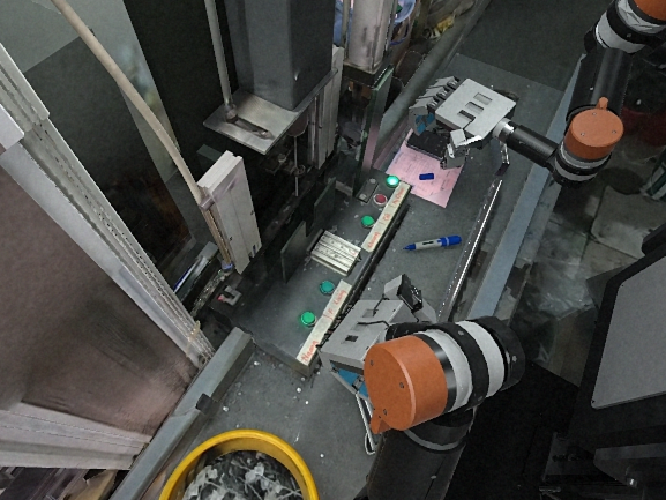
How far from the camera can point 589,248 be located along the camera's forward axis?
205.6 centimetres

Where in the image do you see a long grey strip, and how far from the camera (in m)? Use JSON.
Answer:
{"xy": [494, 285], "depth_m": 0.877}

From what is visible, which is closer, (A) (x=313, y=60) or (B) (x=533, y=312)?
(A) (x=313, y=60)

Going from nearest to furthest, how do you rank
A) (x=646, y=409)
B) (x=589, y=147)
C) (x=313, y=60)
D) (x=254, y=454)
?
(x=313, y=60), (x=646, y=409), (x=589, y=147), (x=254, y=454)

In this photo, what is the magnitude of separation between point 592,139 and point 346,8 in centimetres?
40.6

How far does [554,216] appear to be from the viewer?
213.4cm

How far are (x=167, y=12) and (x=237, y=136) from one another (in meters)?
0.13

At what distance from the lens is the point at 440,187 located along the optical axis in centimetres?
100.9

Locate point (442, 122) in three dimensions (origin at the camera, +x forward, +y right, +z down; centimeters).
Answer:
(82.8, 21.9, -25.6)

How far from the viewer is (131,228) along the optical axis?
1.658ft

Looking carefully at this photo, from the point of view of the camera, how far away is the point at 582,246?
2.06 m

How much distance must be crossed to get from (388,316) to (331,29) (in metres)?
0.35

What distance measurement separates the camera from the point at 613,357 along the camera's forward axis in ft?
2.08

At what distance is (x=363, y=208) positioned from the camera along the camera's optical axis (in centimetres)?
87.4

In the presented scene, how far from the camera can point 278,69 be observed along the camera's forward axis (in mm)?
412

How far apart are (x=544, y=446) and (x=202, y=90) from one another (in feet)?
4.46

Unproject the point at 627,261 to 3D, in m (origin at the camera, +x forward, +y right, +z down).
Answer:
(2.035, 1.401, 0.051)

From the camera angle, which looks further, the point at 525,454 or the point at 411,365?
the point at 525,454
